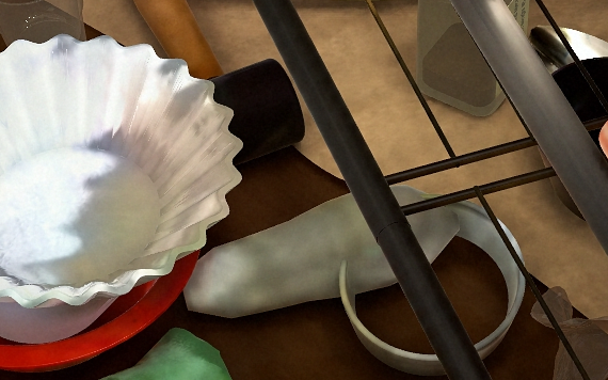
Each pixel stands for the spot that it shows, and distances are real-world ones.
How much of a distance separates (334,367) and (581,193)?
14.59 inches

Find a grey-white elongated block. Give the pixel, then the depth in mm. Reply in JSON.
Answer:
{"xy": [230, 279], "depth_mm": 942}

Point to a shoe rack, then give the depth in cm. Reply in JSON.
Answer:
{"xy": [593, 170], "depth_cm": 59.3}

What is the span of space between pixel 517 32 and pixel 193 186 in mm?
328

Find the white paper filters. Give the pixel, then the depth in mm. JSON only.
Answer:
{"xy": [92, 192], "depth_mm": 961}

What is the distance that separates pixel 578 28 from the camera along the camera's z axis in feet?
3.54

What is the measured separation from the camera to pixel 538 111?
61.0cm

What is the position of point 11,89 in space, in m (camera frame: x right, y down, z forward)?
(-0.132, -0.046, 0.972)

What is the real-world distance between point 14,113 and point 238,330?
0.464 feet

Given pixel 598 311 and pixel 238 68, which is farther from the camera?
pixel 238 68

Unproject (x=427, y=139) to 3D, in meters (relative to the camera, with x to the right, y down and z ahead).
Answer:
(0.059, -0.024, 1.028)

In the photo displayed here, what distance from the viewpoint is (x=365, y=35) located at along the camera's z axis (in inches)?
42.40

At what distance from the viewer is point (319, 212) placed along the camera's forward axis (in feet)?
3.13

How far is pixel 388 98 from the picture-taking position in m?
1.05

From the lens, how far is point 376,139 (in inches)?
40.48

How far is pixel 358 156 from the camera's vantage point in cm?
82.8

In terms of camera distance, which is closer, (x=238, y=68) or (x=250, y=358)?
(x=250, y=358)

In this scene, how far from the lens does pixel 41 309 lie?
0.94 metres

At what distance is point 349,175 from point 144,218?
0.501 ft

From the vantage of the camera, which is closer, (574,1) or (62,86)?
(62,86)
